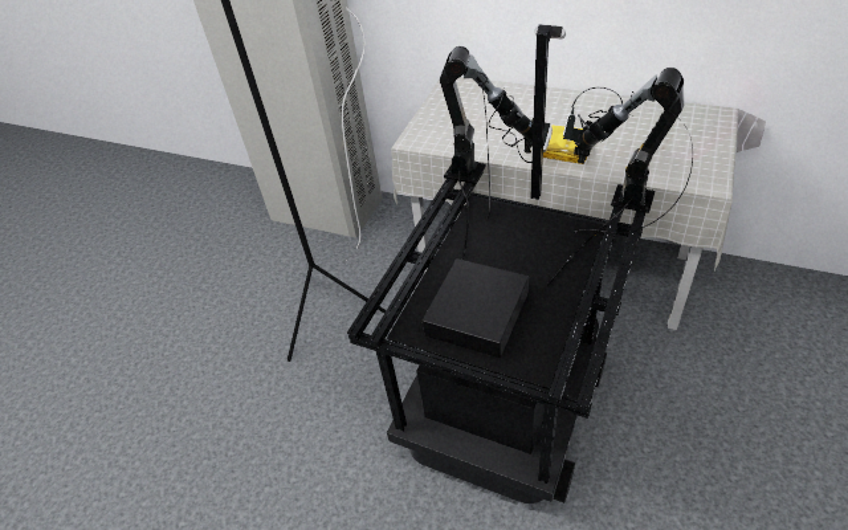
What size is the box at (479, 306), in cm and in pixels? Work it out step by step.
Real size ≈ 23.7 cm
Edges: (436, 294), (516, 317)
Apparent size = sqrt((516 - 436)^2 + (317 - 294)^2) = 83 px
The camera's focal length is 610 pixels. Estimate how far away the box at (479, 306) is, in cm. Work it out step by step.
Distance from the camera = focal length * real size / apparent size = 610 * 23.7 / 83 = 174.2 cm
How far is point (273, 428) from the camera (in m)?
2.41
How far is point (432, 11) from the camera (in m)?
2.53
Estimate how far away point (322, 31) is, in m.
2.47
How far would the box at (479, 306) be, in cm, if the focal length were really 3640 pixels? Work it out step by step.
Distance from the camera = focal length * real size / apparent size = 3640 * 23.7 / 83 = 1039.4 cm
